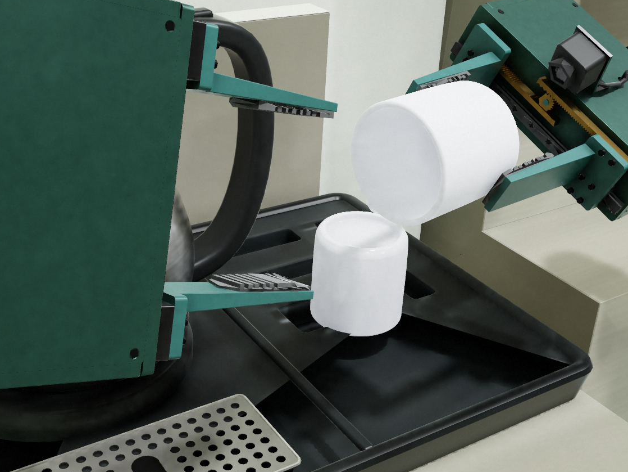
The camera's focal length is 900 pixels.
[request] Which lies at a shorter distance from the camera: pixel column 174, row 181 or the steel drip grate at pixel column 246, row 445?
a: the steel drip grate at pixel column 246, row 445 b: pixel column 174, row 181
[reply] b
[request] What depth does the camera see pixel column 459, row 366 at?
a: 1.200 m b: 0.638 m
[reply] b
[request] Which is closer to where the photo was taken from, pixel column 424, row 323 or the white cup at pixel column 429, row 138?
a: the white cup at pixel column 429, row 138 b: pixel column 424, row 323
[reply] a
